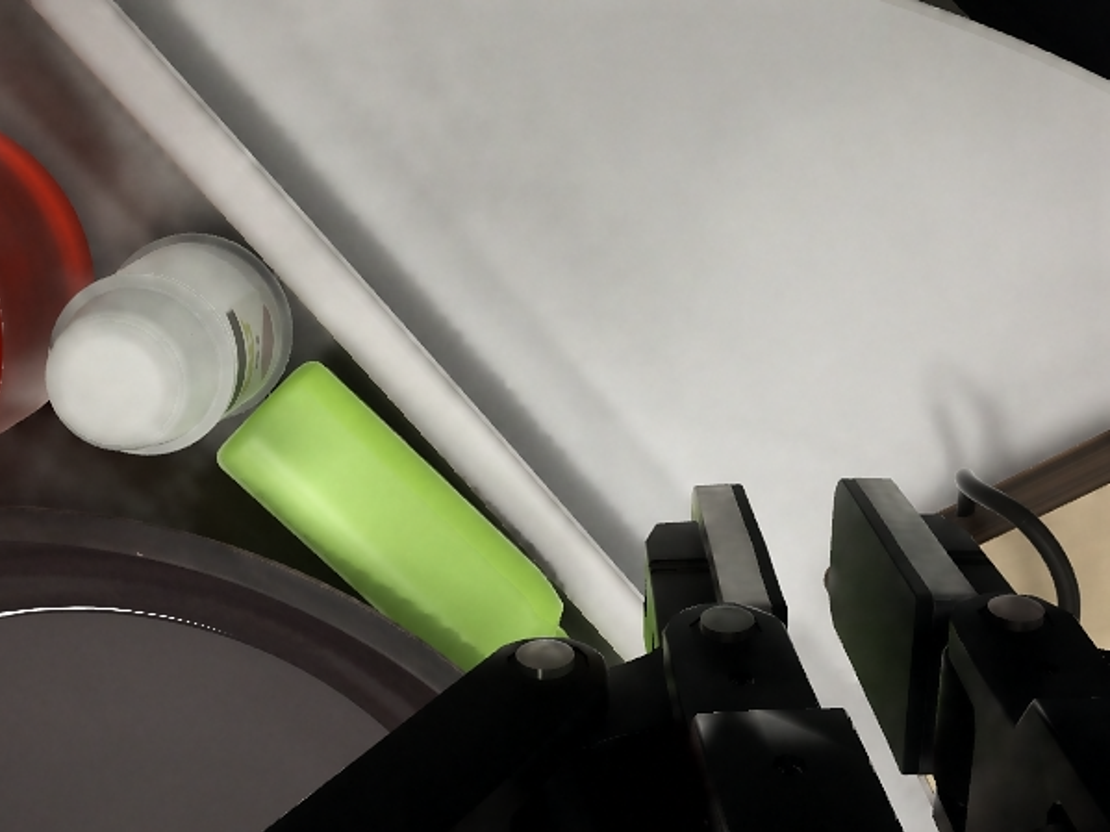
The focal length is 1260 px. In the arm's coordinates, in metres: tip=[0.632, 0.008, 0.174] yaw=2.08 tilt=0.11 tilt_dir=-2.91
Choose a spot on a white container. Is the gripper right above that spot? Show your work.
White container: at (210, 297)
Going straight down, the gripper lands at: (651, 350)
Offset right in the picture ≈ -0.099 m
Offset up in the picture ≈ 0.024 m
Picture right, in the arm's axes = (cos(yaw), sin(yaw)) = (cos(2.08), sin(2.08)) = (-0.487, 0.873)
Picture up, in the arm's axes = (-sin(yaw), cos(yaw)) = (-0.873, -0.487)
Move = offset right × picture right + offset up × picture up = -0.099 × (-0.487, 0.873) + 0.024 × (-0.873, -0.487) = (0.027, -0.098) m
Goal = tip + move = (0.632, 0.008) + (0.027, -0.098) = (0.659, -0.090) m
Distance to move = √(0.027² + (-0.098)²) = 0.102 m
Lined up (within 0.02 m)? 0.102 ≥ 0.02, so no
